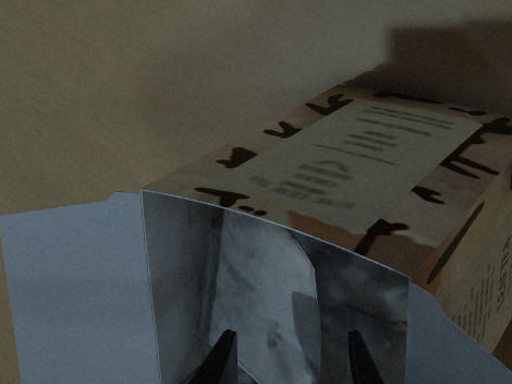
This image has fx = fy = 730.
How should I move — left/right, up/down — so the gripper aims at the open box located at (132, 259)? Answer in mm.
46 mm to the left; 12 mm up.

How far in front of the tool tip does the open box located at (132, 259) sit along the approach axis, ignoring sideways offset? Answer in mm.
Approx. 31 mm.

